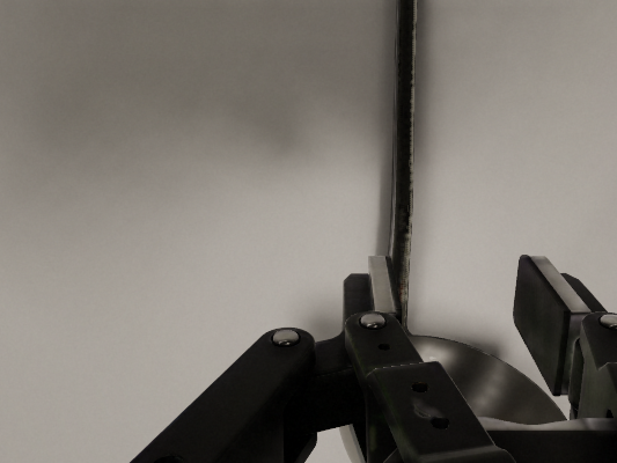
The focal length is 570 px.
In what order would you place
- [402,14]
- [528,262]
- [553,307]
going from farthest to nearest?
[402,14] → [528,262] → [553,307]

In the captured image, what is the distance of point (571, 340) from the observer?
0.418ft

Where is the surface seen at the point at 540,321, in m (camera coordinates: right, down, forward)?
(0.058, 0.022, 0.142)

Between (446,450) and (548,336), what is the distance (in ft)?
0.23

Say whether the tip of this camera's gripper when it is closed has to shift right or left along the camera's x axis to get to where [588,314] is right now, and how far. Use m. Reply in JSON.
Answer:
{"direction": "right", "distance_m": 0.018}

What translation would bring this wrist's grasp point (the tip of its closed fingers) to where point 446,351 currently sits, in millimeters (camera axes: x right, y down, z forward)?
(20, 37, 90)

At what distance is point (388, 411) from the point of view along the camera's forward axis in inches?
3.49

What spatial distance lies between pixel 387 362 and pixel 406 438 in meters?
0.03

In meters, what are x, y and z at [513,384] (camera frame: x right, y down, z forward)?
(0.088, 0.066, 0.243)

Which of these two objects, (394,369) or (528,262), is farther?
(528,262)

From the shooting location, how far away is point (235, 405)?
9.6cm

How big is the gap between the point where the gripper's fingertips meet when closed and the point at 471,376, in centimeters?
10.5

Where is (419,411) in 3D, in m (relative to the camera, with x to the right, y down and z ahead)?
(0.017, 0.027, 0.085)

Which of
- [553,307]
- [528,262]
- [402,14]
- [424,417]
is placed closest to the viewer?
[424,417]

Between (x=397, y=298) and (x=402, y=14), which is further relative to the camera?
(x=402, y=14)

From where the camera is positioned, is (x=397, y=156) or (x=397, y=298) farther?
(x=397, y=156)

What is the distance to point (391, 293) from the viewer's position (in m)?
0.14

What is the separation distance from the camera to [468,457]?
73 mm

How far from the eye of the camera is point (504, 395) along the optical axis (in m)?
0.24

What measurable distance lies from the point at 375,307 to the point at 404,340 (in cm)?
1.9

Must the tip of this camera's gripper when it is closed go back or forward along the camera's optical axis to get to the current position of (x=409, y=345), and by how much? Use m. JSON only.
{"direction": "back", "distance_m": 0.054}

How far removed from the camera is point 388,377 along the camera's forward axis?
9.4 centimetres

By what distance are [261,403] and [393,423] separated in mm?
23

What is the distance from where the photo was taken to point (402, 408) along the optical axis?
8.6cm

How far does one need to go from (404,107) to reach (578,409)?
0.460 ft

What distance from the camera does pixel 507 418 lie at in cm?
24.2

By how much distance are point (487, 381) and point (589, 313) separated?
13.5 cm
